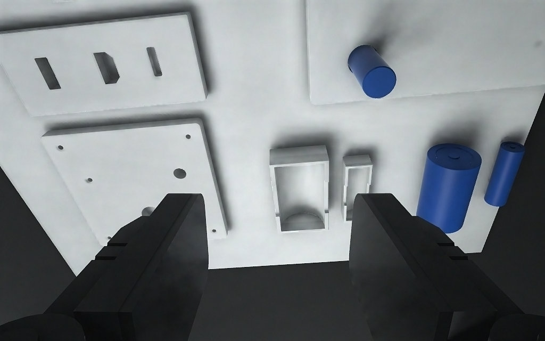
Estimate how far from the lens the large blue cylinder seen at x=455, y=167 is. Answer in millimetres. 214 mm
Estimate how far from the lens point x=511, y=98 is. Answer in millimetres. 218 mm
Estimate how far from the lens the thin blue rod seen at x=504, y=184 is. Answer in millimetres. 241 mm
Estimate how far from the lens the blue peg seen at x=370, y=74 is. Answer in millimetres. 159 mm
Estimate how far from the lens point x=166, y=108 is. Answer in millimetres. 222 mm
